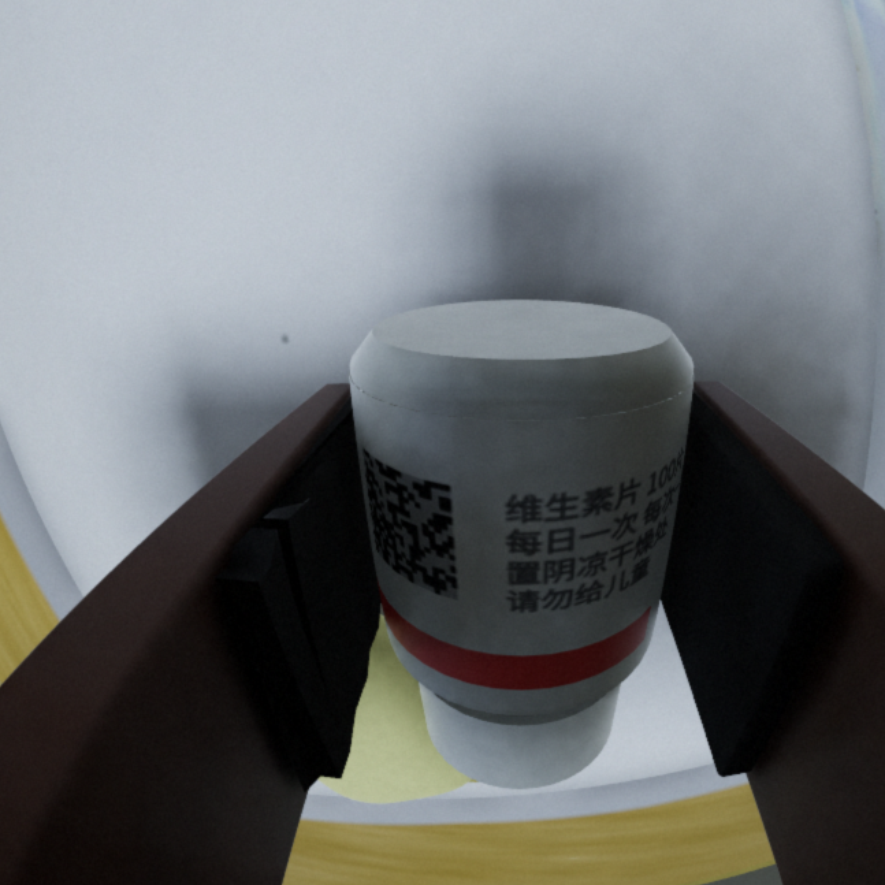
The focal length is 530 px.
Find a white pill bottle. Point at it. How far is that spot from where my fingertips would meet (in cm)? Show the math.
Where the fingertips would meet: pixel (523, 484), depth ≈ 6.6 cm
White pill bottle: pixel (543, 415), depth ≈ 3.9 cm
Forward = object depth - fingertip depth = 3.9 - 6.6 = -2.7 cm
Right of the fingertips ≈ 0.1 cm
Down from the fingertips ≈ -0.9 cm
Straight-line distance = √(forward² + right² + down²) = √((-2.7)² + 0.1² + (-0.9)²) = 2.8 cm
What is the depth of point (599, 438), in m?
0.041
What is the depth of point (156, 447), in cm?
9.5
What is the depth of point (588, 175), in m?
0.077
